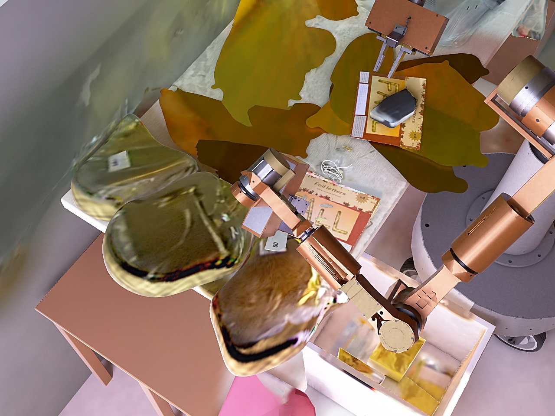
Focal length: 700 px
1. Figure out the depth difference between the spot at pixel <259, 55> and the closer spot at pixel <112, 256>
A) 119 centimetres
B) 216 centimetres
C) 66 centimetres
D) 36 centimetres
D
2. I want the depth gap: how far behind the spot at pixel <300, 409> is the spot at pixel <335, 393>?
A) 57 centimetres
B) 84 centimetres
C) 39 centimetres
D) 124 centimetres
A
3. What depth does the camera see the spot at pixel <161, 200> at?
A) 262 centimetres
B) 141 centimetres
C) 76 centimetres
B
